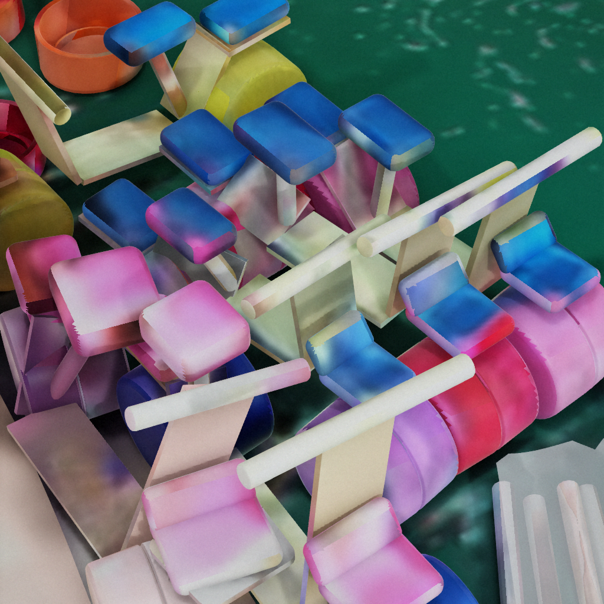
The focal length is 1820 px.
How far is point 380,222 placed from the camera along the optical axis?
1.333ft

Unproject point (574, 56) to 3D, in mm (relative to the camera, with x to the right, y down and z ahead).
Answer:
(82, -74, 546)

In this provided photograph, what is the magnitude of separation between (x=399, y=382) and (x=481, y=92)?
0.511ft

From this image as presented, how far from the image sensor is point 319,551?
0.358 metres

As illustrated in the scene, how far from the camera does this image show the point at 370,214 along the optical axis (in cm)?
47.0

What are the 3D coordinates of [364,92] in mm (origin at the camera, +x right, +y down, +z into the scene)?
(19, -62, 539)

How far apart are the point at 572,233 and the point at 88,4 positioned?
0.169 metres

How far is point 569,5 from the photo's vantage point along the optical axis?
0.563 m

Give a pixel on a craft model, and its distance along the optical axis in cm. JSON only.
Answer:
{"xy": [211, 554], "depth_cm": 37.9}

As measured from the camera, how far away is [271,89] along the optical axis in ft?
1.668

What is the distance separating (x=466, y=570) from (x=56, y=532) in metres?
0.095

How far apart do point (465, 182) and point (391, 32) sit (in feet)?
0.508

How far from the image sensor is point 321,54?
0.552 m

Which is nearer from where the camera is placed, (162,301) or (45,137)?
(162,301)

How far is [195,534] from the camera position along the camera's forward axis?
383mm

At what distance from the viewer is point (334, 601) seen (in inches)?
14.11

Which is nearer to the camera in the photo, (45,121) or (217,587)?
(217,587)

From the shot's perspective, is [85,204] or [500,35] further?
[500,35]
